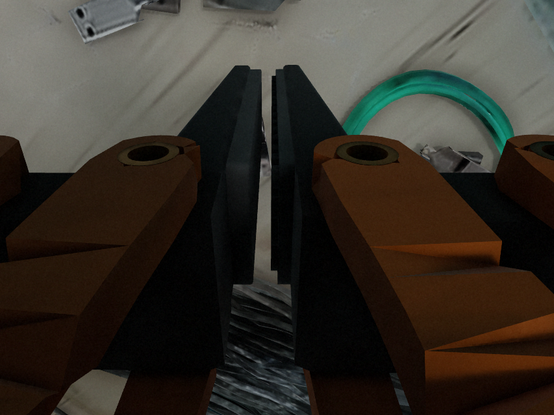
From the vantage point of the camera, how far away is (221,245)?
4.4 centimetres

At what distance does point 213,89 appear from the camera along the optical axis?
158mm

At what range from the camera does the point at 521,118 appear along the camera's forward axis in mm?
166

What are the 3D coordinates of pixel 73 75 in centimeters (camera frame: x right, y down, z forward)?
(-8.5, -5.5, 15.4)

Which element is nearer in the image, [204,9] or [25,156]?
[204,9]

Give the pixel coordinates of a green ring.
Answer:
(425, 82)

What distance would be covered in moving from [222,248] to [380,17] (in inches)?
5.31

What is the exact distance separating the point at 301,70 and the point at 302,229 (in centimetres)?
6.9

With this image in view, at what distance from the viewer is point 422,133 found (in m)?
0.169

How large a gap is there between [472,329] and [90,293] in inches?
0.77

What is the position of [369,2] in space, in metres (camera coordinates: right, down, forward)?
(0.034, -0.076, 0.143)

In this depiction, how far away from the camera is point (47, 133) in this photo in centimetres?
16.7

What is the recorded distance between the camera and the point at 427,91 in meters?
0.154

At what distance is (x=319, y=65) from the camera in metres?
0.154

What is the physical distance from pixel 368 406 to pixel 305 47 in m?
0.137

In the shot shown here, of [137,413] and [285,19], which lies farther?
[285,19]

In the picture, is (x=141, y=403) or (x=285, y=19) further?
(x=285, y=19)

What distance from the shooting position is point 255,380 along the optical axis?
0.226 m
